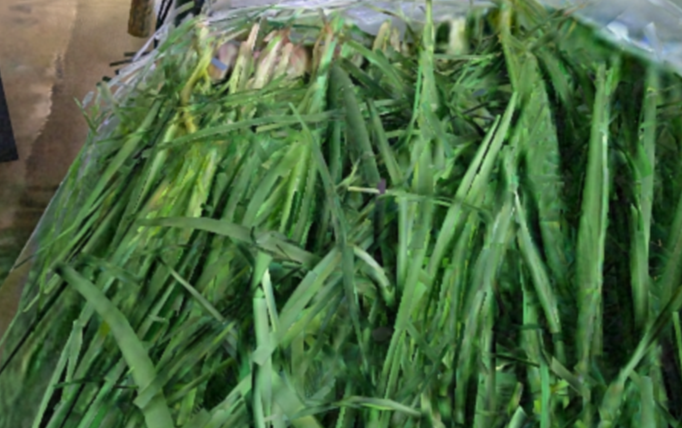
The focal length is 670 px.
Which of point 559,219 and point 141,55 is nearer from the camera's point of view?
point 559,219

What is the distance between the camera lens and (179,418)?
21.8 centimetres

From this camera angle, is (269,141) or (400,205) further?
(269,141)

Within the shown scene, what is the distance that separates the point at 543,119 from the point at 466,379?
13.4 cm

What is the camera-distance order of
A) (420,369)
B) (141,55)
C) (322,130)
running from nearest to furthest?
1. (420,369)
2. (322,130)
3. (141,55)

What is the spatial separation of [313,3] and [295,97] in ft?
0.18

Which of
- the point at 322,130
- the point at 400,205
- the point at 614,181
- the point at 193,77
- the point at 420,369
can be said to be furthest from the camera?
the point at 193,77

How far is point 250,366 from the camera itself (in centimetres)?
20.7

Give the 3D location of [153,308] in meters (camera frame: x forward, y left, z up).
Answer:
(0.233, 0.067, -0.033)

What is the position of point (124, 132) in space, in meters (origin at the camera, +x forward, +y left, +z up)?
(0.323, 0.107, 0.040)

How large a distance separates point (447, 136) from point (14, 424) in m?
0.19

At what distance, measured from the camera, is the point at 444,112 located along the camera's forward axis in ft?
0.94

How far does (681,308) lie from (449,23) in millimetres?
191

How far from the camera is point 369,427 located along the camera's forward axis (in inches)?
7.49

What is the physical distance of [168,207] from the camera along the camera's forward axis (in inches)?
10.64

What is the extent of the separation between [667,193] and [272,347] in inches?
6.42

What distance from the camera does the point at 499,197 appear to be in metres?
0.24

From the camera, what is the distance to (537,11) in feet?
1.05

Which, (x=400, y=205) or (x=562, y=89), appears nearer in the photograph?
(x=400, y=205)

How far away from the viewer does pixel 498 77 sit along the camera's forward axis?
314 mm

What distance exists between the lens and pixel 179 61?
349mm

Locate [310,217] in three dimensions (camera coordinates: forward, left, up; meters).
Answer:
(0.266, 0.012, -0.001)

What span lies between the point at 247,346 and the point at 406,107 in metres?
0.13
